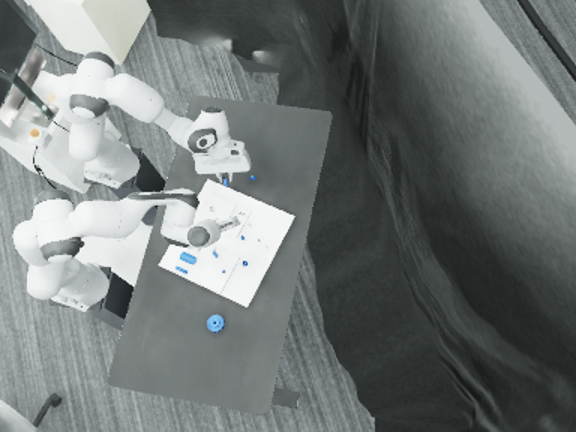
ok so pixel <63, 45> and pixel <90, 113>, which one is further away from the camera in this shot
pixel <63, 45>

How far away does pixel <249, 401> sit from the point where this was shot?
2.40 metres

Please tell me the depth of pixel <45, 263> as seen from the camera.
2.18 metres

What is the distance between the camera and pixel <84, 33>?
3.67 metres

